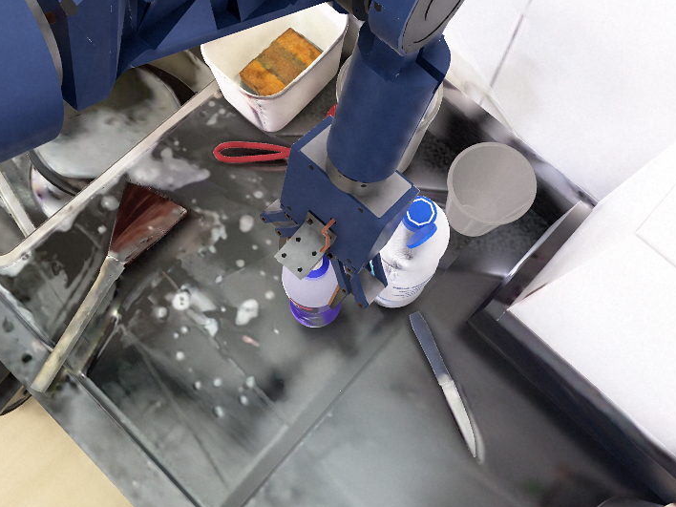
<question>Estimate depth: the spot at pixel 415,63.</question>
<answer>28.1 centimeters</answer>
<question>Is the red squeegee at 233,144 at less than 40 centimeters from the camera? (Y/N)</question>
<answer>N</answer>
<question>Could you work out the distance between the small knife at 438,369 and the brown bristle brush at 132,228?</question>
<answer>41.5 centimeters</answer>
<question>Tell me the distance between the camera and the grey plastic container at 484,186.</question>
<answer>73.0 centimeters</answer>
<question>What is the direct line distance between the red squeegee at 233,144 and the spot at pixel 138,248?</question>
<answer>18.5 centimeters</answer>
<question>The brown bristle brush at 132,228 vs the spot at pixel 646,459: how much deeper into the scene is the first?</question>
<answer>12.8 centimeters</answer>
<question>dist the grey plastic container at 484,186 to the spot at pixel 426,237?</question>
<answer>30.1 centimeters</answer>
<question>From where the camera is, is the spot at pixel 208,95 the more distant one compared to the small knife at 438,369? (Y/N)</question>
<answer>Y</answer>
